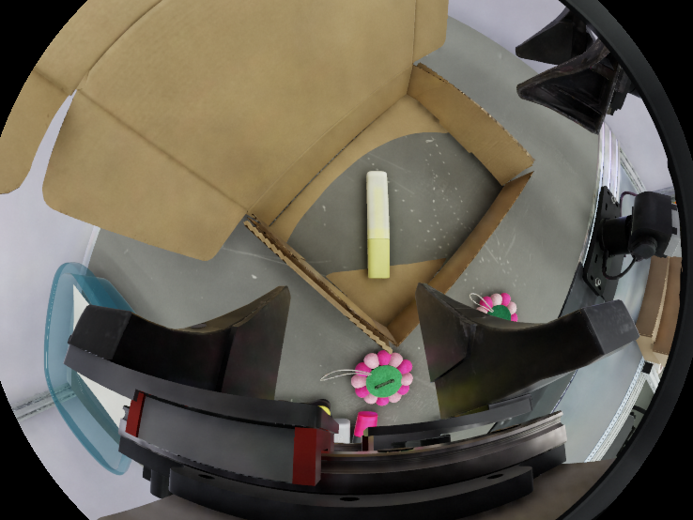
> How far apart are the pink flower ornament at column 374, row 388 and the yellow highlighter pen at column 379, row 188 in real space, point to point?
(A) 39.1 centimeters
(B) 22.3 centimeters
B
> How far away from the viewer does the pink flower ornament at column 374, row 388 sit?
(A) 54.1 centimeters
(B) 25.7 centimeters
B
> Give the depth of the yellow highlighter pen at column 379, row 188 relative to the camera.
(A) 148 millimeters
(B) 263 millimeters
B
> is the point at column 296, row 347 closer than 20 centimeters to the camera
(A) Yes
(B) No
B
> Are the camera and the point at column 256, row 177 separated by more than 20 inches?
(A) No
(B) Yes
A
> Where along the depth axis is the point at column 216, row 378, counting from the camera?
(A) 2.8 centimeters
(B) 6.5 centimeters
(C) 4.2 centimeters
B
